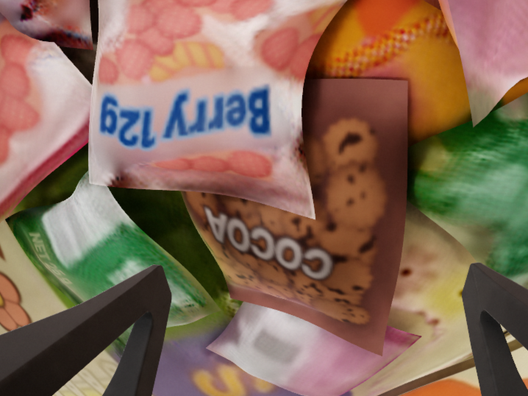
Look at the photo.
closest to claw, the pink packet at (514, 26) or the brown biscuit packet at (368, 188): the brown biscuit packet
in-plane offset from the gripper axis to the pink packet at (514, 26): 2.3 inches to the right; 2.9 inches up
